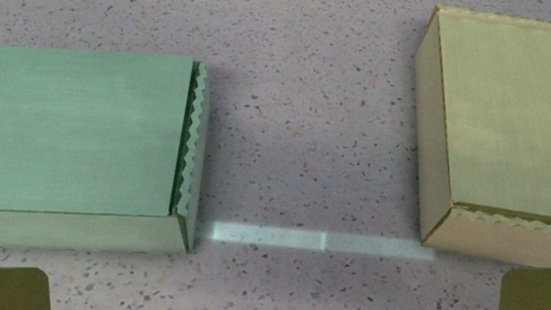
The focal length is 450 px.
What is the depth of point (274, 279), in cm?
23.0
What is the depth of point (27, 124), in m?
0.224
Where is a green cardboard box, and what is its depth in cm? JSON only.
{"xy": [27, 147], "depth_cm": 21.7}
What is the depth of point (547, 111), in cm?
24.8
